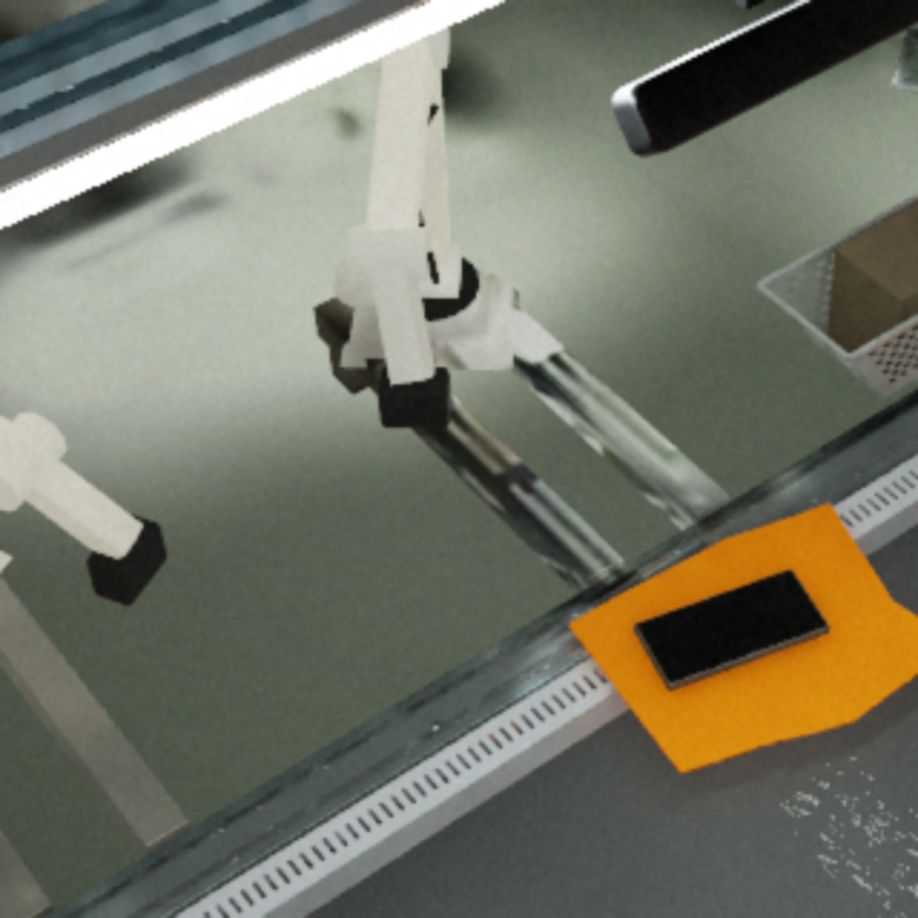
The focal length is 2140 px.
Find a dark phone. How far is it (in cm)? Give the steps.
Pixel: (750, 638)
Edge pixels: (648, 659), (811, 600)
Span in the image = sqrt((811 - 648)^2 + (659 - 600)^2) = 173 px
Real span ≈ 15.6 cm
Depth = focal length * real span / span in the image = 2140 * 15.6 / 173 = 193.0 cm
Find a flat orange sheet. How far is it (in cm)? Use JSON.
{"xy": [707, 721], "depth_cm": 179.5}
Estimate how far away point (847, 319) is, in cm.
206.6
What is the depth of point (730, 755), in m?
1.769
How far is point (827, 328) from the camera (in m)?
2.116
